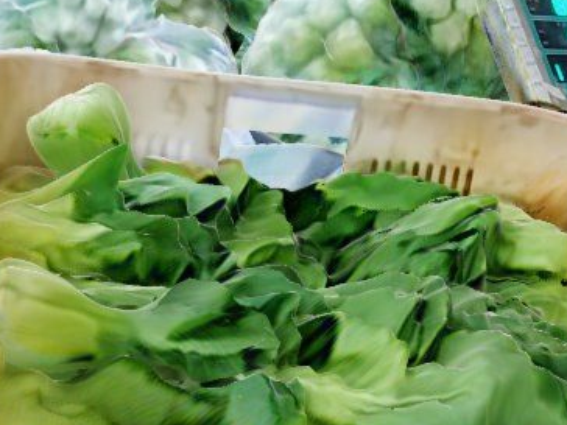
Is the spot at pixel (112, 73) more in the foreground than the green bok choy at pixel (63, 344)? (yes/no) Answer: No.
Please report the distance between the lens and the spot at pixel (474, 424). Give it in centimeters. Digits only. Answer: 49.0
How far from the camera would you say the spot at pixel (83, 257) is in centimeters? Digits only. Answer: 55.7
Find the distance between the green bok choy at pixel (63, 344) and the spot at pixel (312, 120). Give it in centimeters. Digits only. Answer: 34.1
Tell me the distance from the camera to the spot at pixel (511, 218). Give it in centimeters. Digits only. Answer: 76.5
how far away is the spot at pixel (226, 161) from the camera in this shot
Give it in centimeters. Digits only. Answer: 75.5
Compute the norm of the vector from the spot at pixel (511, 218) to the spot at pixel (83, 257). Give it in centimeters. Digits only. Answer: 34.3
